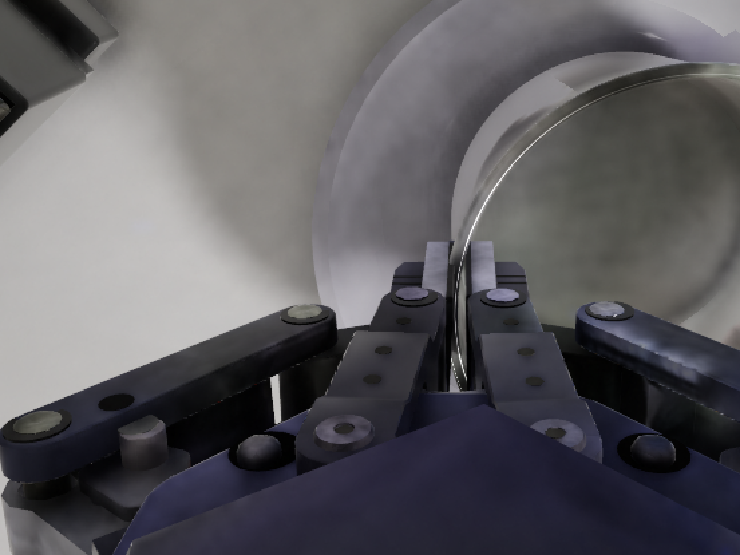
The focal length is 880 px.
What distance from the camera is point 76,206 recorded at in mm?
285

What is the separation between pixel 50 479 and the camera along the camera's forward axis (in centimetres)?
12.4

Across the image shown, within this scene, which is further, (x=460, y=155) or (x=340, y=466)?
(x=460, y=155)

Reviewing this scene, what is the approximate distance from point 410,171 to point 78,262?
0.111 meters

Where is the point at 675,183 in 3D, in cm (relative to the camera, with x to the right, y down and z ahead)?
(9.1, -2.8, 25.4)

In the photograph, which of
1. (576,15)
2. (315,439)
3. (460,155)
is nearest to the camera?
(315,439)

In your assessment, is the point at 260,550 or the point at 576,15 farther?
the point at 576,15

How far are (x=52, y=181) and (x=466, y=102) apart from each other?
0.425 ft

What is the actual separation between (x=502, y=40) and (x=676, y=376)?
137 mm

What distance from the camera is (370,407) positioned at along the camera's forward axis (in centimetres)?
11.3

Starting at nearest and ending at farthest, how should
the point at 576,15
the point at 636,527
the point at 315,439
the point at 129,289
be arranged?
the point at 636,527 < the point at 315,439 < the point at 576,15 < the point at 129,289

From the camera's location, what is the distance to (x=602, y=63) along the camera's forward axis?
21.1 cm

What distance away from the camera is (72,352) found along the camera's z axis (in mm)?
303

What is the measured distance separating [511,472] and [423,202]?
0.667ft

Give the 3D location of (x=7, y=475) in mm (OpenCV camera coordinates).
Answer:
(-47, 26, 124)

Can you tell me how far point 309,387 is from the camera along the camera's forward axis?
0.513 feet

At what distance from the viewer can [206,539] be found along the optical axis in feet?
0.244

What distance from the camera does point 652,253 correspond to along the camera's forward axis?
0.262 meters

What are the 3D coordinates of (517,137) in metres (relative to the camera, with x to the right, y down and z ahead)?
(0.032, -0.031, 0.191)

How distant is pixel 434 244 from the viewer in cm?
19.9

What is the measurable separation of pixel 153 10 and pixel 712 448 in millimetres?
200
